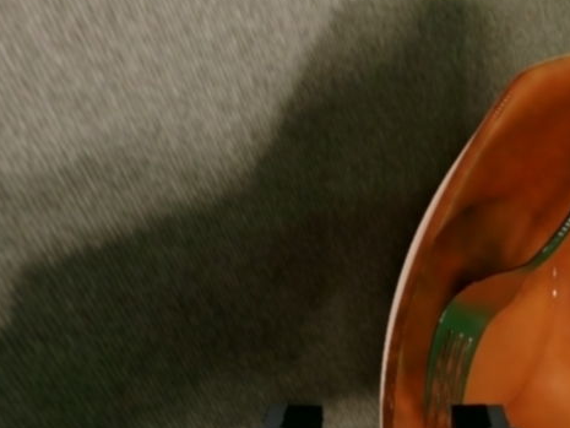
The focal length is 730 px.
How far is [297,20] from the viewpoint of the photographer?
0.732ft

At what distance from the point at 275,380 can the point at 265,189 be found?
6.2 centimetres

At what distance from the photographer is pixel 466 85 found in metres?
0.268

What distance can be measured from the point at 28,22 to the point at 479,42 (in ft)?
0.523

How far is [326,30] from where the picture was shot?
23.0 centimetres

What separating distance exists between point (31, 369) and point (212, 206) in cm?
6.3

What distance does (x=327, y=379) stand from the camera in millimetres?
249

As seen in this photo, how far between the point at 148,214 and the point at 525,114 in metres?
0.119

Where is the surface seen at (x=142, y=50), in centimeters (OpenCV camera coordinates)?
(-3.6, -4.2, 19.8)

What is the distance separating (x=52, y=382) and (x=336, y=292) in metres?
0.092

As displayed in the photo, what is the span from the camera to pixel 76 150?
7.57 inches

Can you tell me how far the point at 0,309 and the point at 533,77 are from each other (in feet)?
0.486

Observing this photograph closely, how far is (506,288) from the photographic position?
0.882 feet

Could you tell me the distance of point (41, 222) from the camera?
0.623 ft

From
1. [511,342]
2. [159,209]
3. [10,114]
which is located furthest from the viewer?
[511,342]

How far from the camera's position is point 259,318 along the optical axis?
0.230 metres

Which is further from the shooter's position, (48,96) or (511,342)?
(511,342)

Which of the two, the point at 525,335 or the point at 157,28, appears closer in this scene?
the point at 157,28

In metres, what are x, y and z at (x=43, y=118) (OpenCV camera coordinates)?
(-0.057, -0.023, 0.187)

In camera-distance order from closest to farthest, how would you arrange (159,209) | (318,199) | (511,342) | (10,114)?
(10,114), (159,209), (318,199), (511,342)

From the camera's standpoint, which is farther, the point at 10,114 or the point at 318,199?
the point at 318,199

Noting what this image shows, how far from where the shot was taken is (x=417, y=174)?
0.260 meters

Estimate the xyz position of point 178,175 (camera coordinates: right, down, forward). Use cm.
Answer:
(-2.9, -1.0, 20.8)
